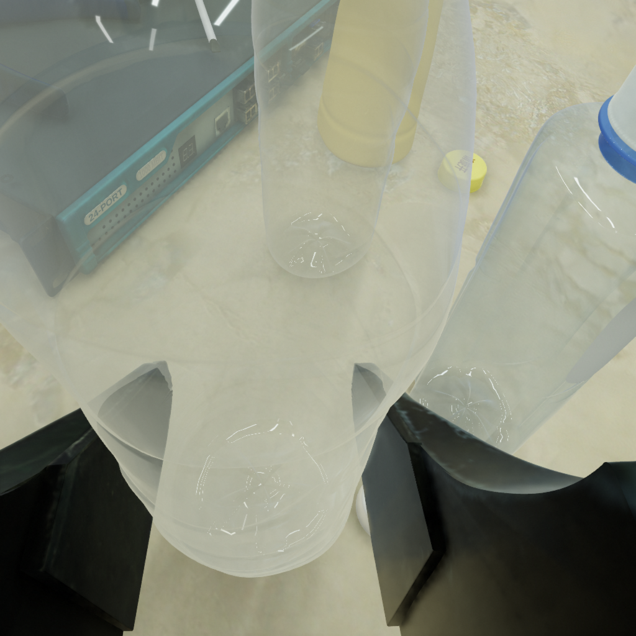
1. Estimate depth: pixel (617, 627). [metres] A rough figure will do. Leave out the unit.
0.04
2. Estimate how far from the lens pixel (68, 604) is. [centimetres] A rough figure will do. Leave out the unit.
9
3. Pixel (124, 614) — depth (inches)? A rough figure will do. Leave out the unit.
4
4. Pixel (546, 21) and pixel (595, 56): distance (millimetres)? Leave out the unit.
62
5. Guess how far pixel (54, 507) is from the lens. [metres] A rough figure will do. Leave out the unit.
0.08
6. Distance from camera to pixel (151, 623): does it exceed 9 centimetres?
yes
